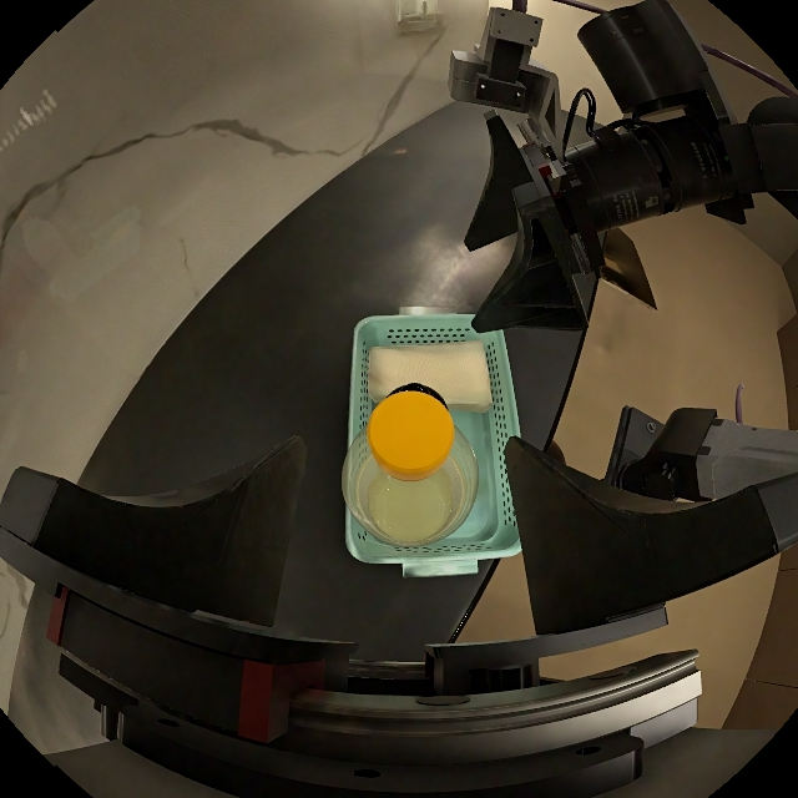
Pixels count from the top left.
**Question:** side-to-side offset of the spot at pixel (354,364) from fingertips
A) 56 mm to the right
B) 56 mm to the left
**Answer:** B

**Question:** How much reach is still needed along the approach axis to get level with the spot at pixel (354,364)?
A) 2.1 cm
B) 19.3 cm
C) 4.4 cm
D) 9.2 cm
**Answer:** B

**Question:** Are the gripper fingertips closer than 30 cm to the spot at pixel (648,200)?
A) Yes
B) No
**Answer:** A

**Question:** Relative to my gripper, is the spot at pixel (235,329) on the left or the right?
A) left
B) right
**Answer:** A

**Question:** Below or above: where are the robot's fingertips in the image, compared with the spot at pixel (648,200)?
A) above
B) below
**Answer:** B

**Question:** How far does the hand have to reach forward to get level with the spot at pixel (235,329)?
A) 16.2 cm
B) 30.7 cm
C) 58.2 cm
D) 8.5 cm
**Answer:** B

